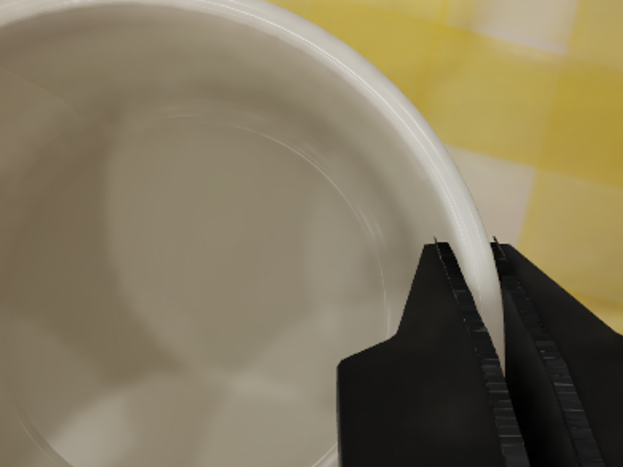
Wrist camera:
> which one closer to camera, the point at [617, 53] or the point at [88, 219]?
point at [88, 219]
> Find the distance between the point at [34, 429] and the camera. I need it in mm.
183
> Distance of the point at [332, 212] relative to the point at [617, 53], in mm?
93
